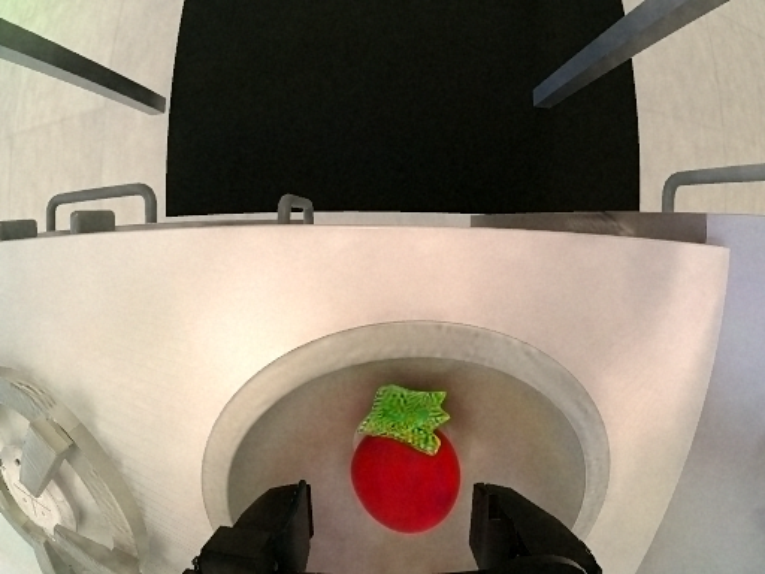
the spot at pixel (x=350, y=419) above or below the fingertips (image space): above
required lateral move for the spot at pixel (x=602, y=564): right
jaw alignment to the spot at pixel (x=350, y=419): 1.9cm left and 1.4cm up
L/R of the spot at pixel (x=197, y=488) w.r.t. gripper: left
